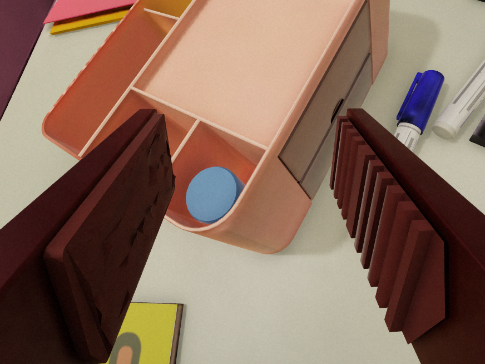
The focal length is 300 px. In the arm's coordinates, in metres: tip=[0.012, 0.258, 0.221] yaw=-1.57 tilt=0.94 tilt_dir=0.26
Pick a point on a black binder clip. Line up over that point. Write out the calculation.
Black binder clip: pixel (484, 137)
Going straight down, the gripper lands at: (326, 231)
Error right in the image ≈ 0.105 m
Error up in the image ≈ 0.047 m
Image right, in the arm's axes = (cos(yaw), sin(yaw)) = (cos(-1.57), sin(-1.57)) = (0.001, -1.000)
Image up, in the arm's axes = (-sin(yaw), cos(yaw)) = (1.000, 0.001)
Move = error right · image right + error up · image up = 0.105 · (0.001, -1.000) + 0.047 · (1.000, 0.001) = (0.047, -0.105) m
New position = tip + move = (0.012, 0.258) + (0.047, -0.105) = (0.059, 0.153) m
Distance to move = √(0.047² + (-0.105)²) = 0.115 m
Already lined up (within 0.02 m)? 0.115 ≥ 0.02, so no
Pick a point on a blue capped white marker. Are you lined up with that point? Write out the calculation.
Blue capped white marker: pixel (457, 111)
Going straight down, the gripper lands at: (326, 231)
Error right in the image ≈ 0.093 m
Error up in the image ≈ 0.064 m
Image right, in the arm's axes = (cos(yaw), sin(yaw)) = (cos(-1.57), sin(-1.57)) = (0.001, -1.000)
Image up, in the arm's axes = (-sin(yaw), cos(yaw)) = (1.000, 0.001)
Move = error right · image right + error up · image up = 0.093 · (0.001, -1.000) + 0.064 · (1.000, 0.001) = (0.064, -0.093) m
New position = tip + move = (0.012, 0.258) + (0.064, -0.093) = (0.076, 0.165) m
Distance to move = √(0.064² + (-0.093)²) = 0.113 m
Lined up (within 0.02 m)? 0.113 ≥ 0.02, so no
